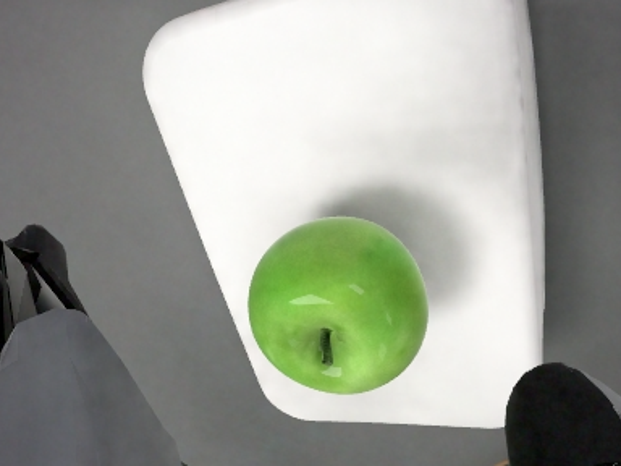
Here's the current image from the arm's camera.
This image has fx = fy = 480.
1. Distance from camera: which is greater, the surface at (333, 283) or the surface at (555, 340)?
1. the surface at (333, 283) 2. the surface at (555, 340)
2
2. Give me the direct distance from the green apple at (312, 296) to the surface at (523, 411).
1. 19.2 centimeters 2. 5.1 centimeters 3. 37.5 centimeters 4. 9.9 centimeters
4
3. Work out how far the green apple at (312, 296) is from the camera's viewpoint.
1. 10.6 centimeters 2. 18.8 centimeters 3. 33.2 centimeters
2
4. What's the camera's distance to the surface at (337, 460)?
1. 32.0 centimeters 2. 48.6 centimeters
2
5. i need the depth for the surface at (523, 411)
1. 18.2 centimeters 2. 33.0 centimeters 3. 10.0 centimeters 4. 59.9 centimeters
3
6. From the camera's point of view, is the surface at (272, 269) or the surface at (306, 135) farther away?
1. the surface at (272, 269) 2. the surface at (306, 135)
2
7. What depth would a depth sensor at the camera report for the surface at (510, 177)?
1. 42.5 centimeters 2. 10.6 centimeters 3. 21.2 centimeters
3
